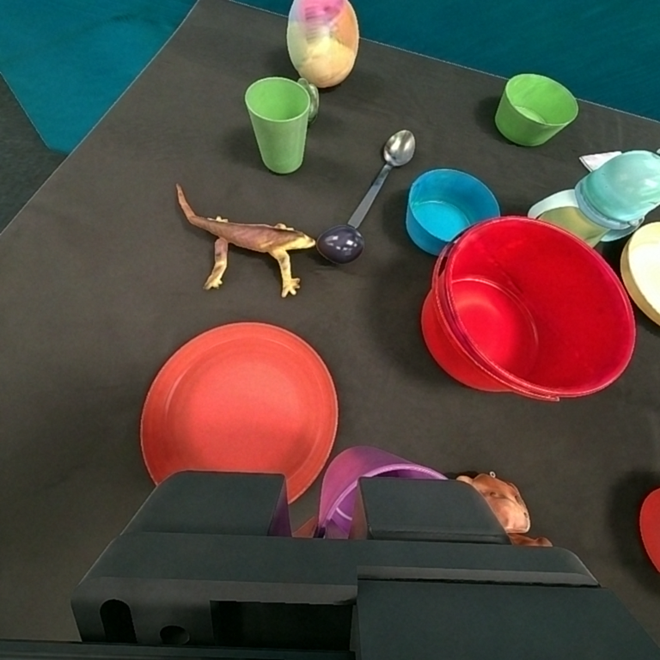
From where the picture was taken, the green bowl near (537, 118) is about forty-eight centimetres away.
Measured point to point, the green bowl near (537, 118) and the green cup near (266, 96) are forty-six centimetres apart.
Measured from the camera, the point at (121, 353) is thirty centimetres away.
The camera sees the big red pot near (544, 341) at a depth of thirty-three centimetres.
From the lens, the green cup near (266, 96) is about thirty-five centimetres away.
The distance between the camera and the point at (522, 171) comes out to forty-four centimetres.
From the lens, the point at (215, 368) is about thirty centimetres away.
